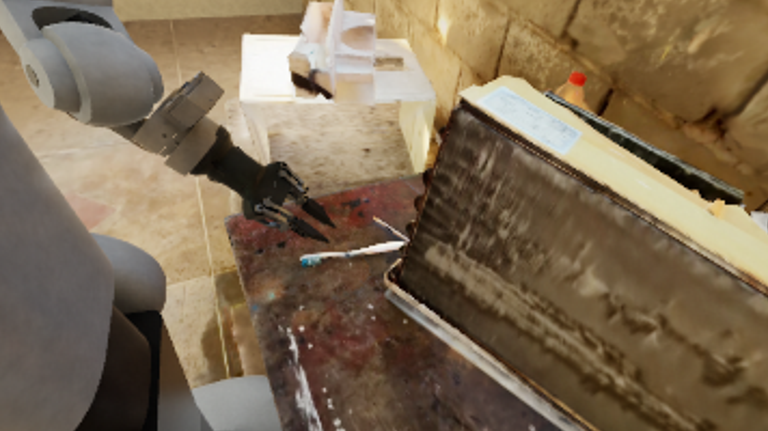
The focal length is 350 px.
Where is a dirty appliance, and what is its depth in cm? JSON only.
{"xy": [695, 341], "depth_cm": 29.7}
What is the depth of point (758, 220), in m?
0.38
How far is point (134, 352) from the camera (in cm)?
28.9
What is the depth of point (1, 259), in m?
0.15
